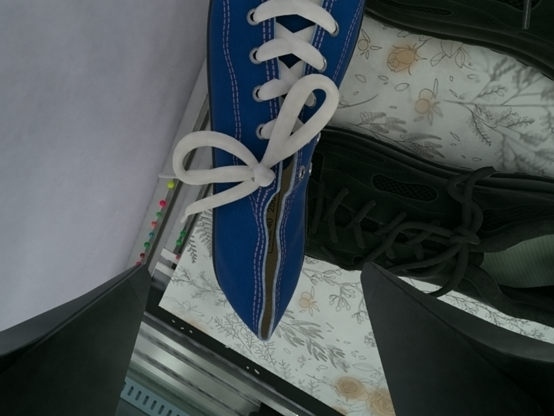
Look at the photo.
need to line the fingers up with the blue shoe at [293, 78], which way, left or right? Right, no doubt.
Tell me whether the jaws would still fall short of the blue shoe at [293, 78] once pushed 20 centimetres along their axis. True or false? false
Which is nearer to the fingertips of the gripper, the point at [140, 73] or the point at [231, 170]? The nearer one: the point at [231, 170].
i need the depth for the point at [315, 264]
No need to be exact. Roughly 34 centimetres from the viewpoint.
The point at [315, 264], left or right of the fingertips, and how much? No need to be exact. Best guess: 5 centimetres to the right.
